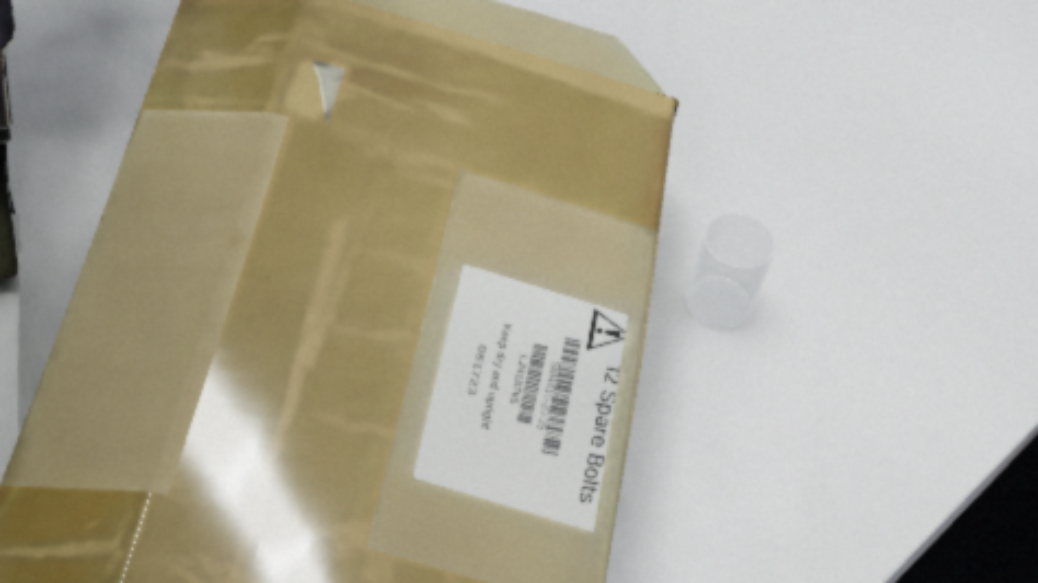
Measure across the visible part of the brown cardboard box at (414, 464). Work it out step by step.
Real size ≈ 15.7 cm
Opposite edges: (46, 366), (614, 517)
Size in pixels = √((614 - 46)² + (517 - 366)²) = 588 px
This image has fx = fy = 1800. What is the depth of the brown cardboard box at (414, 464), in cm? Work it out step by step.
Distance from the camera = focal length × real size / size in pixels = 1800 × 15.7 / 588 = 48.1 cm
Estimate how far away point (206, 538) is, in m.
0.448
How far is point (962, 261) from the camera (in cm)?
60.4
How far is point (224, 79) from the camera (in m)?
0.536
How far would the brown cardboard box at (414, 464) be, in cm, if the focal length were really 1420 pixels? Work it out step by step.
Distance from the camera = focal length × real size / size in pixels = 1420 × 15.7 / 588 = 37.9 cm
